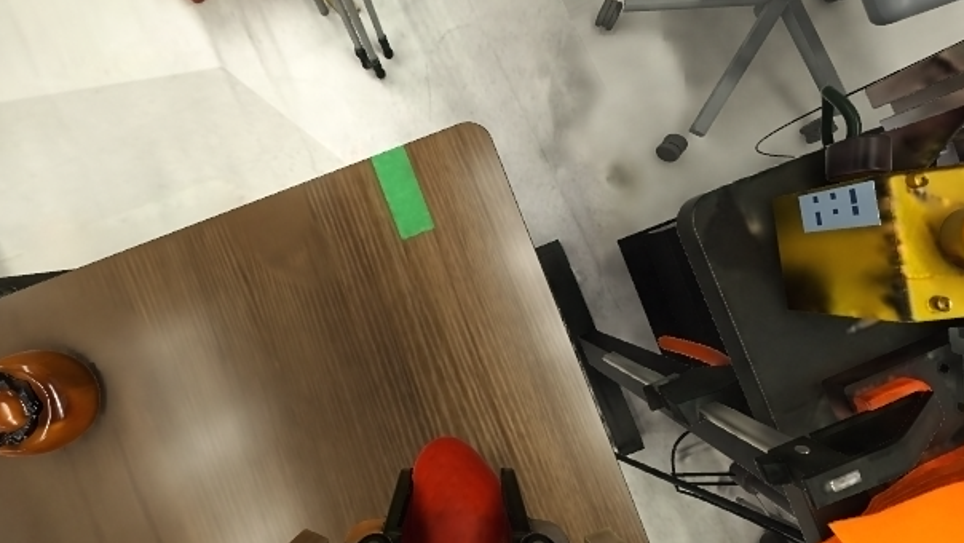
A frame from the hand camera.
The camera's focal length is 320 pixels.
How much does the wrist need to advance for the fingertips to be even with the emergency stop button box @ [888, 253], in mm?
18 mm
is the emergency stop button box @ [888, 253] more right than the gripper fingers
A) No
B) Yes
B)
